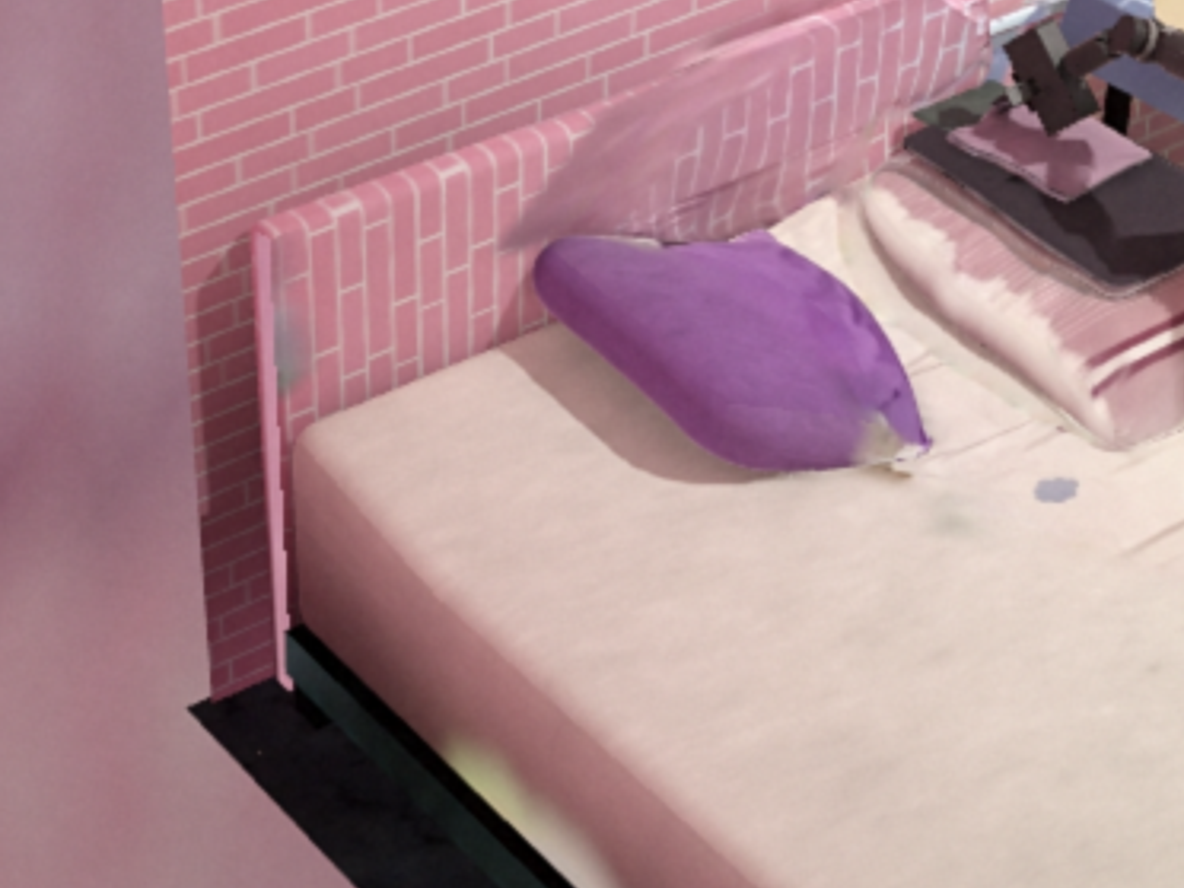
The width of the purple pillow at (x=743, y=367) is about 49 centimetres.
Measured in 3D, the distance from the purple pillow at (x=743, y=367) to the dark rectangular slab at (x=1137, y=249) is 65 centimetres.
